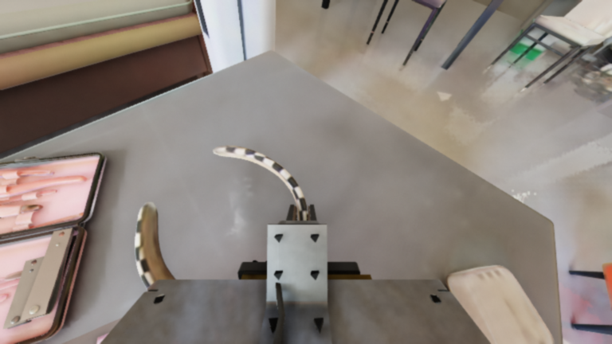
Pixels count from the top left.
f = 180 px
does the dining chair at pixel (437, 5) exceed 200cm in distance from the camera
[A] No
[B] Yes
A
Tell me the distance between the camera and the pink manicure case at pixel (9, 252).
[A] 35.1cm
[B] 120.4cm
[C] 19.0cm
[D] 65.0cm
C
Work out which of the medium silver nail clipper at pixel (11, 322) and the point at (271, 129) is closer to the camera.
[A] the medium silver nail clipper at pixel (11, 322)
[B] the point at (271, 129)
A
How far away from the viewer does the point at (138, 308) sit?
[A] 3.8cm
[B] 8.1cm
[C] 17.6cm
B
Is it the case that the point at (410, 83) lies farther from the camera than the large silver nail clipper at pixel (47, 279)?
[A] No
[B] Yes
B
